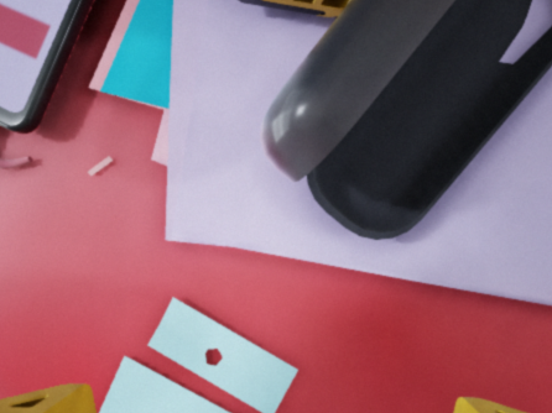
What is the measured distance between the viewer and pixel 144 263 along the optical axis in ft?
0.579

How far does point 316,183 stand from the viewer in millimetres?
144

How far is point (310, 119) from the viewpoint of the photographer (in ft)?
0.310

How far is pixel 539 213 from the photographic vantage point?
143 millimetres

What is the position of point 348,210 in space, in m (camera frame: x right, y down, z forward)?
(0.029, 0.002, 0.150)

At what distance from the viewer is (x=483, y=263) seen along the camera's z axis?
0.146 m

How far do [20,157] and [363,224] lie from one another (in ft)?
0.548

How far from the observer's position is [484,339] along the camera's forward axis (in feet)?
0.483

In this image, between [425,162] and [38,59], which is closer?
[425,162]

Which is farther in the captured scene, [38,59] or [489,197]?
[38,59]

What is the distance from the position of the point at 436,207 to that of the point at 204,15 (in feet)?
0.426

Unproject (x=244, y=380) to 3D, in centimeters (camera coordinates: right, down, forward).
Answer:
(-1.4, 7.6, 16.1)

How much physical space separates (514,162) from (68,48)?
0.195 metres

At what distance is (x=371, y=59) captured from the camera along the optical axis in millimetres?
92

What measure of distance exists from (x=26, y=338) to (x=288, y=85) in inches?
6.92

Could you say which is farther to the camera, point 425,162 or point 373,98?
point 425,162

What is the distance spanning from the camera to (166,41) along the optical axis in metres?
0.181

